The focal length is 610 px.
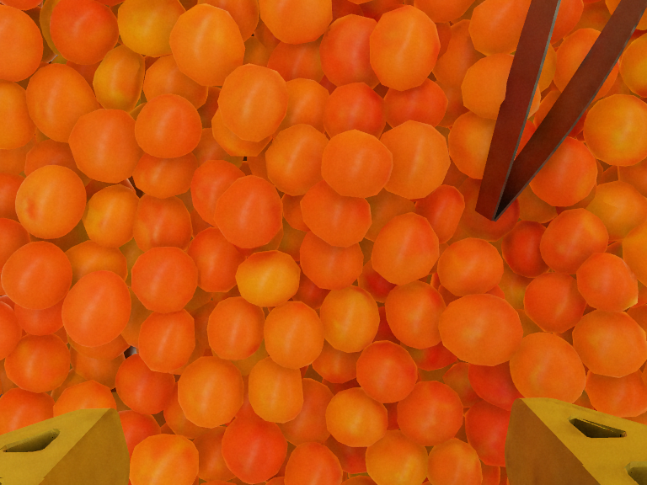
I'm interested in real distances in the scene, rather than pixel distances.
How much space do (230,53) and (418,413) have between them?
0.177 metres

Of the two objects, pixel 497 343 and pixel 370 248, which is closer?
pixel 497 343

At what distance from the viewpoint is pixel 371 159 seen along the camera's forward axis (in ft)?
0.731

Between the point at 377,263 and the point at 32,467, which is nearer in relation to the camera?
the point at 32,467

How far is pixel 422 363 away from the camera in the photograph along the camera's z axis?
29.0 cm

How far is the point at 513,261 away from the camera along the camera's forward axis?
283mm

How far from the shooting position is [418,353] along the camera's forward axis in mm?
288

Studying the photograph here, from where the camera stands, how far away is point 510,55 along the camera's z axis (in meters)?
0.243

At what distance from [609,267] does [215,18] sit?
18.8 cm

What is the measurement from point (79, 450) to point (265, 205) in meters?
0.173

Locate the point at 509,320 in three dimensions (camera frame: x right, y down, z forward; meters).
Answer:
(0.077, 0.032, 0.251)

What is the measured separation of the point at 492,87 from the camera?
23.9 centimetres

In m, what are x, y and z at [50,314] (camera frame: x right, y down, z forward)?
(-0.129, 0.034, 0.285)

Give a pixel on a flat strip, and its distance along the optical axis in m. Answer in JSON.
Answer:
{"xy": [505, 188], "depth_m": 0.254}

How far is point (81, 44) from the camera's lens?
0.264m

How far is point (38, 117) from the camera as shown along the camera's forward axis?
26.3 centimetres

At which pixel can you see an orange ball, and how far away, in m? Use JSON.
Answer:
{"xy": [548, 369], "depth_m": 0.246}

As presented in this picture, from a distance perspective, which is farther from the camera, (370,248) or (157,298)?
(370,248)

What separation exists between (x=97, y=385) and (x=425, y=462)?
0.522ft
